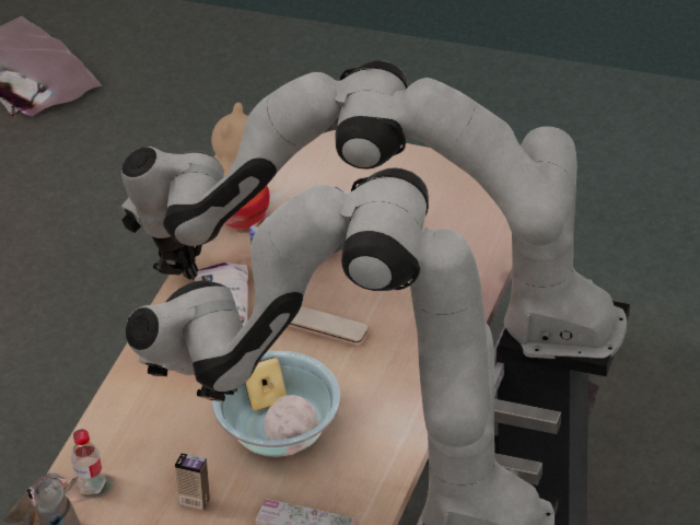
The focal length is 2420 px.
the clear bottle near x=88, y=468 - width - 0.05 meters
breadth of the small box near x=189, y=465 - 0.05 meters
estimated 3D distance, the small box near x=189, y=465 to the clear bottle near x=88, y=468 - 0.19 meters
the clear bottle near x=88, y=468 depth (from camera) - 4.19 meters
